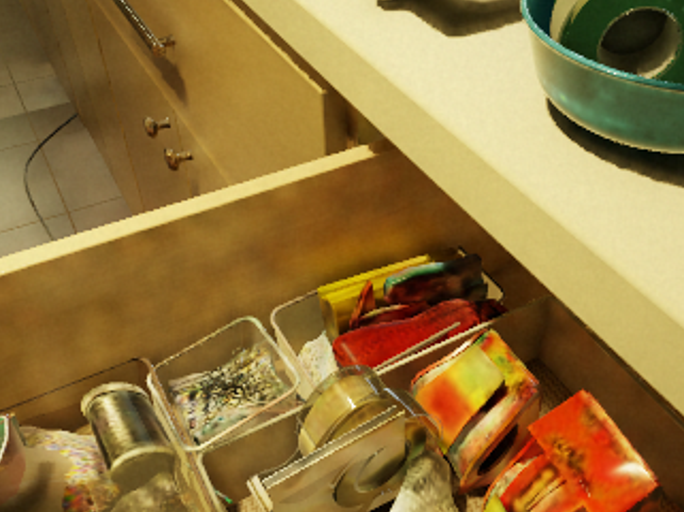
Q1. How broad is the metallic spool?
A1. Approx. 1.3 inches

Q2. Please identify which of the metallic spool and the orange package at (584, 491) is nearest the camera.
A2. The orange package

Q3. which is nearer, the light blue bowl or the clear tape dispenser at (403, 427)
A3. The light blue bowl

